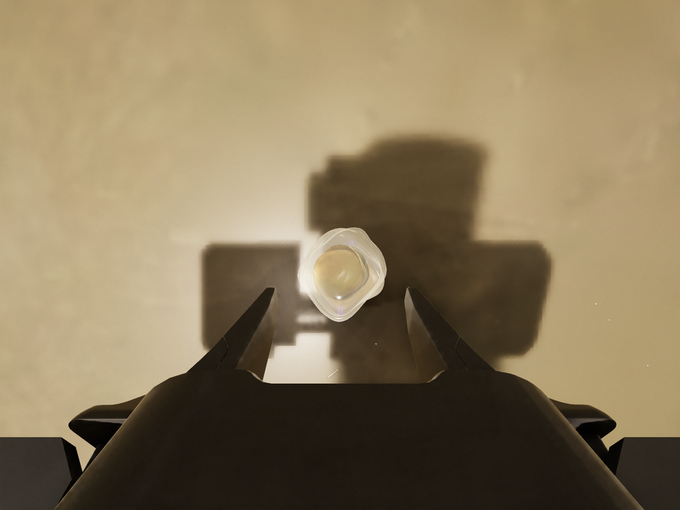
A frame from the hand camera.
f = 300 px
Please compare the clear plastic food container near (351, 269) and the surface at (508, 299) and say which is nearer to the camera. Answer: The clear plastic food container near (351, 269)
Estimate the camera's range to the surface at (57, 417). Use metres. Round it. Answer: 0.19 m
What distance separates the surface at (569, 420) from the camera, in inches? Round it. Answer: 3 in
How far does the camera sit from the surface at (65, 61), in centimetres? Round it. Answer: 16 cm
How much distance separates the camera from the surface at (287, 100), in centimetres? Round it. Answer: 16 cm
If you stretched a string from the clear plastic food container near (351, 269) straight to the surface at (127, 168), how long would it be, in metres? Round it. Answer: 0.14 m
